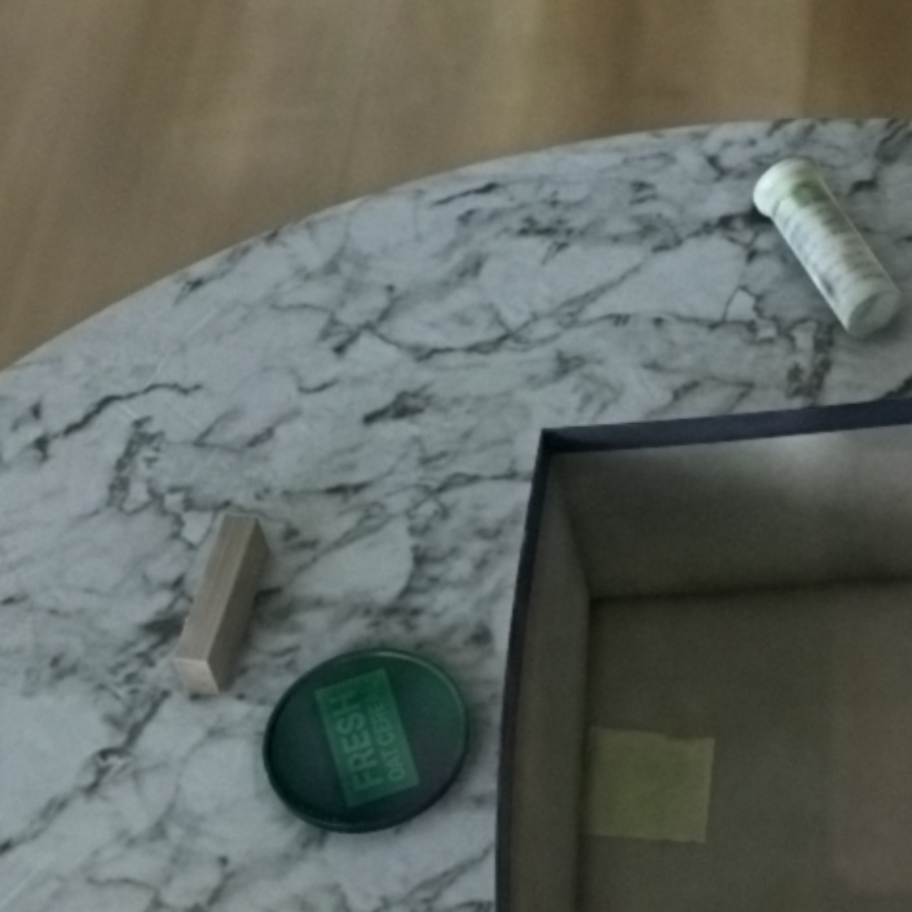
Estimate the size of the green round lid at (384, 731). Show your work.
True size ≈ 8.5 cm
Endpoints: (271, 788), (462, 693)
Size in the image = √((462 − 271)² + (788 − 693)²) = 213 px
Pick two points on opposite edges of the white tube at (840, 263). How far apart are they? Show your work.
True size ≈ 9.2 cm
Endpoints: (774, 165), (883, 328)
Size in the image = √((883 − 774)² + (328 − 165)²) = 196 px
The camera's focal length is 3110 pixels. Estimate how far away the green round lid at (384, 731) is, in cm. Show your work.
Depth = focal length × true size ÷ size in the image = 3110 × 8.5 ÷ 213 = 124.1 cm
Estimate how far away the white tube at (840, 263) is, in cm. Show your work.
Depth = focal length × true size ÷ size in the image = 3110 × 9.2 ÷ 196 = 146.0 cm
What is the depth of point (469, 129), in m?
2.535
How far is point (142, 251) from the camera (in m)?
2.485
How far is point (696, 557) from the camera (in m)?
1.278
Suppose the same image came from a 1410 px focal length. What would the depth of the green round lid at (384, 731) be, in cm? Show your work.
Depth = focal length × true size ÷ size in the image = 1410 × 8.5 ÷ 213 = 56.3 cm
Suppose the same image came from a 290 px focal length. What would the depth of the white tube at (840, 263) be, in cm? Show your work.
Depth = focal length × true size ÷ size in the image = 290 × 9.2 ÷ 196 = 13.6 cm
